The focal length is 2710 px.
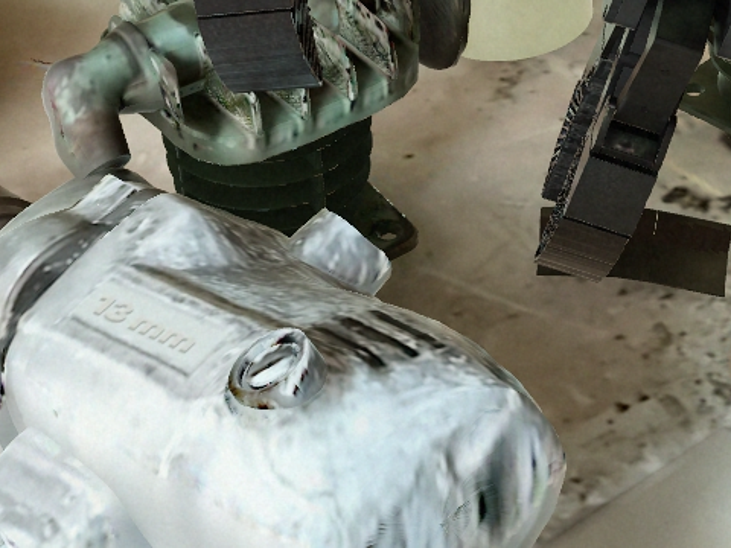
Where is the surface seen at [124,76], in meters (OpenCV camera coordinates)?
(-0.086, -0.070, 0.964)

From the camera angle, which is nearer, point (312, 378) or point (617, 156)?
point (312, 378)

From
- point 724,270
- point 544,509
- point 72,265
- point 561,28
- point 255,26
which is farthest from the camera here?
point 561,28

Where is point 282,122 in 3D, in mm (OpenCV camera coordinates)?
(-30, -54, 964)

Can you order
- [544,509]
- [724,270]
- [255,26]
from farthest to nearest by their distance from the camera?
[724,270], [544,509], [255,26]

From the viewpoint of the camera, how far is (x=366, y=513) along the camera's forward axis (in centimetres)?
76.4

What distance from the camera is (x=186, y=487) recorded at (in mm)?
786

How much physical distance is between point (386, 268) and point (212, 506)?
0.447 ft

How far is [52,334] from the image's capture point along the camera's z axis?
2.828ft

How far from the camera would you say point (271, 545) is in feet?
2.510

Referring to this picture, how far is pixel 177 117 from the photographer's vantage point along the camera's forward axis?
967 millimetres

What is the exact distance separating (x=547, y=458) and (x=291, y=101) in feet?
0.746

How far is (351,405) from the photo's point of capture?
0.775 meters

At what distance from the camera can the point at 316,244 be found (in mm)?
880

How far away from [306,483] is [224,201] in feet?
0.836

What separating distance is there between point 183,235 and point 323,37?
13.1 centimetres

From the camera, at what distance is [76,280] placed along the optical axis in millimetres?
879

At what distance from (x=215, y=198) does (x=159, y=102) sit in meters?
0.050

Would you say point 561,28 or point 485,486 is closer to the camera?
point 485,486

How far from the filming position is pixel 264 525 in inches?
30.19

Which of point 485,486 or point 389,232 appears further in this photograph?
point 389,232

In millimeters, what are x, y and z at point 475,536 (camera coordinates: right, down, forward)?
(32, 76, 785)
